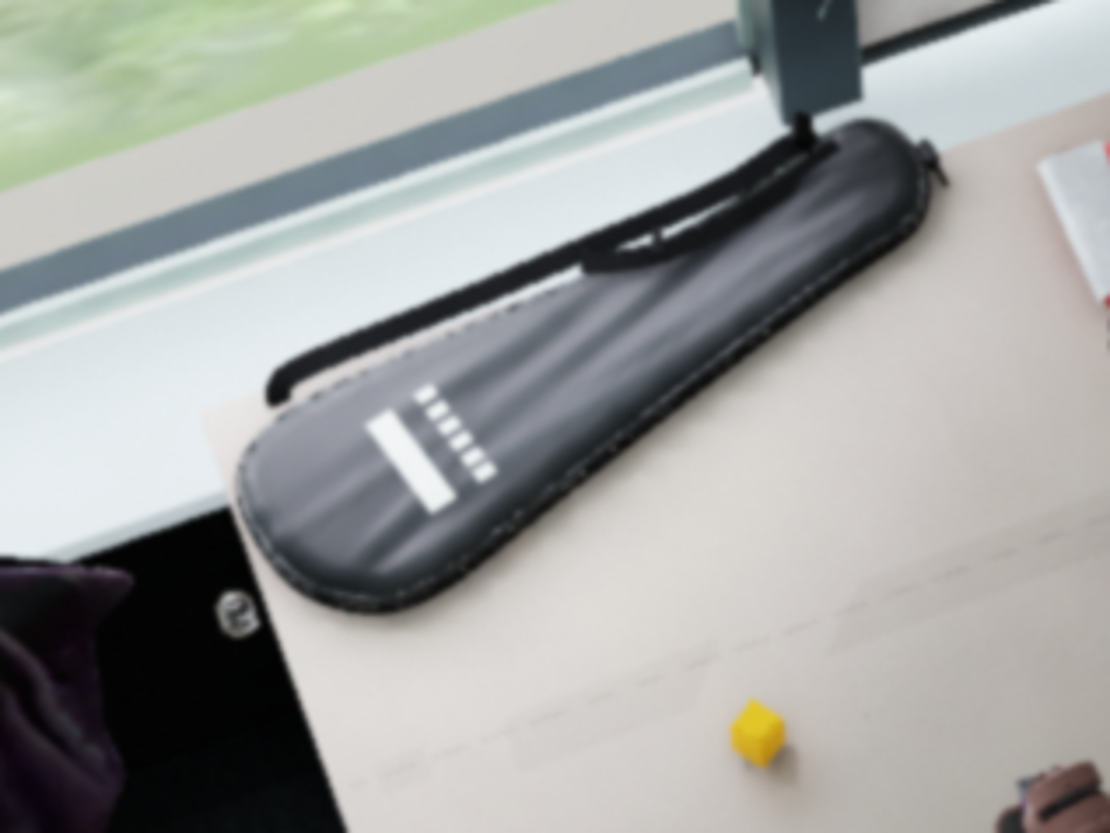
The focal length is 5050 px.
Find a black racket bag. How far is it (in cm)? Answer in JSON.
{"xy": [334, 467], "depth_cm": 424.4}
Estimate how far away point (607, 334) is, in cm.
430.8
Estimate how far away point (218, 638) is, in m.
4.859
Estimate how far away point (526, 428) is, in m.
4.256
